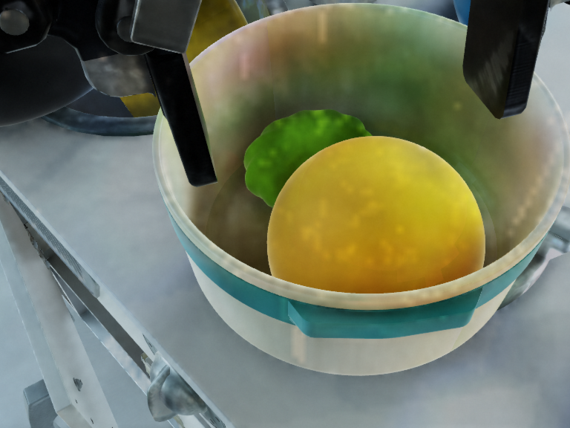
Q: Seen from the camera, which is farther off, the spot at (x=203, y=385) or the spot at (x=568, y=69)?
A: spot at (x=568, y=69)
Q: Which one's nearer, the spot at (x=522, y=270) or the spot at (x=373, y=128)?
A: spot at (x=522, y=270)
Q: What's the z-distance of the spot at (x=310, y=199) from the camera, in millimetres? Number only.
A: 167
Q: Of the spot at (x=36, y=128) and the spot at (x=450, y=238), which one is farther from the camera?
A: spot at (x=36, y=128)
